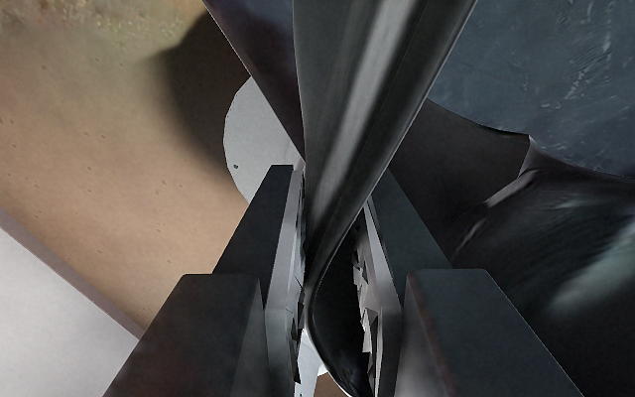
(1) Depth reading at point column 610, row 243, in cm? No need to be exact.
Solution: It's 9 cm away.
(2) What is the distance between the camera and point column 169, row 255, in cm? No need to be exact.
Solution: Somewhere near 172 cm.
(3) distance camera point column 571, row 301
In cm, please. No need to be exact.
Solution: Its depth is about 9 cm.
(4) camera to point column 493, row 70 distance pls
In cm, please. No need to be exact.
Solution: Roughly 25 cm from the viewpoint.
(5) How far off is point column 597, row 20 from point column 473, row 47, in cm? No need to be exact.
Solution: My estimate is 7 cm.
